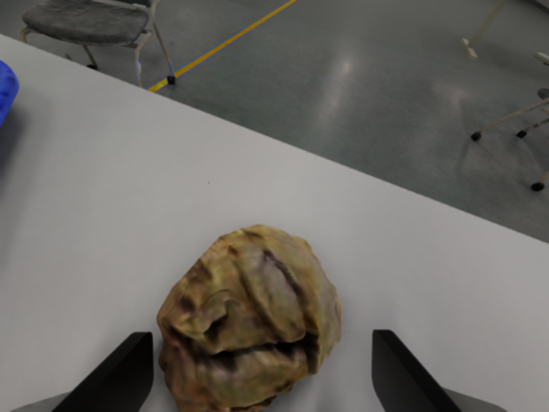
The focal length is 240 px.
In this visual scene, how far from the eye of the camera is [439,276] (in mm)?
159

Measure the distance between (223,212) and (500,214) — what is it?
1.726m

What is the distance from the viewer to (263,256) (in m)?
0.096

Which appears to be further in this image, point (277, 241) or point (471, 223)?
point (471, 223)

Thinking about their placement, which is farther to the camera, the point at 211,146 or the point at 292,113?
the point at 292,113

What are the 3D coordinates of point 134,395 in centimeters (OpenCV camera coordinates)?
(-4.3, 5.9, 7.4)

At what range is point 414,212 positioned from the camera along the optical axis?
0.190m

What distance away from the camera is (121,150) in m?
0.181

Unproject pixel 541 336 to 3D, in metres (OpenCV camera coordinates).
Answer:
(0.162, 0.079, 0.145)

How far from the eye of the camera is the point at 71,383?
0.331 feet

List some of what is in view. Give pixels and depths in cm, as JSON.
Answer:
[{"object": "chair", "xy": [62, 21], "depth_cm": 104.8}]

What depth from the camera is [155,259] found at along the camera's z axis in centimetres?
13.7

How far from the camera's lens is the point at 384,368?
76 millimetres

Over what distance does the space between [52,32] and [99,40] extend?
0.613ft

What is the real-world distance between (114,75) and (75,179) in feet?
6.019

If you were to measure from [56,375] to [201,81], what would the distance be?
1.859m

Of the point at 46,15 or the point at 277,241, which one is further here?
the point at 46,15

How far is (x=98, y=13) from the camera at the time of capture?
115.2 centimetres
